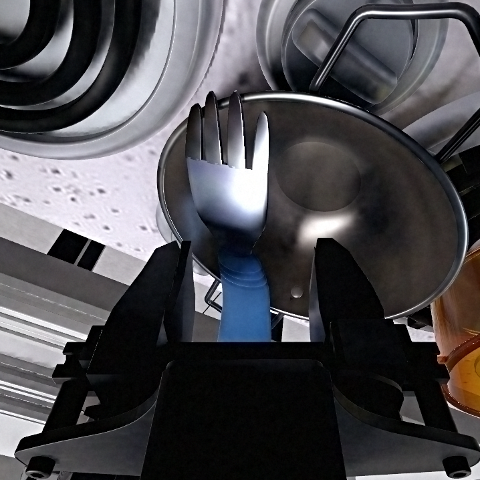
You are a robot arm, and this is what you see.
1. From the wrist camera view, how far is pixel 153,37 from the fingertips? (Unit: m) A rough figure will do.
0.08 m
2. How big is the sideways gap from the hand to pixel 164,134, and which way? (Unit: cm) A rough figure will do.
3 cm to the left
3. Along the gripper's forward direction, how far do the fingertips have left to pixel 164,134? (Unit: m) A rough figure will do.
0.04 m
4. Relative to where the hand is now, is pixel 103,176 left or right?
left
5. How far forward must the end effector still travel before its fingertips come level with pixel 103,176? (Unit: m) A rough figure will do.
0.04 m
